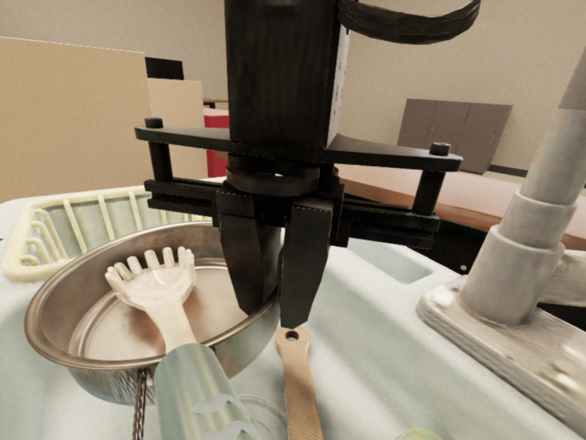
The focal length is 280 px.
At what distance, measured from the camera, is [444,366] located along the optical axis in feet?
0.405

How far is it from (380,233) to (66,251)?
294 millimetres

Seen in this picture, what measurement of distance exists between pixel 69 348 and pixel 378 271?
16.2 centimetres

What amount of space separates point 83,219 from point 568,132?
0.338 m

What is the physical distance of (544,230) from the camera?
114 mm

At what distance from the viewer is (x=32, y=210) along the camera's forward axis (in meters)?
0.223

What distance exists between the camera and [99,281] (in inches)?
5.30

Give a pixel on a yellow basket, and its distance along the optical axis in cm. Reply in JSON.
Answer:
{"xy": [13, 251], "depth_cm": 16.6}

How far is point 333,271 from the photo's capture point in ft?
0.597

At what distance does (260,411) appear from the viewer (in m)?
0.149

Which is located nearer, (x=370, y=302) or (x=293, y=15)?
(x=293, y=15)

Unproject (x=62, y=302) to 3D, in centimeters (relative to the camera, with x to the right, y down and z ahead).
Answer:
(-9.5, 3.4, 11.3)

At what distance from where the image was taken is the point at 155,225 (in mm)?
300

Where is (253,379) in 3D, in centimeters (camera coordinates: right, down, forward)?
(-2.4, 9.8, 16.5)

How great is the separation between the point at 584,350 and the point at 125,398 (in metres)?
0.182

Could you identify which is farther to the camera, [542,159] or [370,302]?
[370,302]

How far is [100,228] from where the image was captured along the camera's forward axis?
0.898ft

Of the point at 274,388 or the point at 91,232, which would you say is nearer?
the point at 274,388
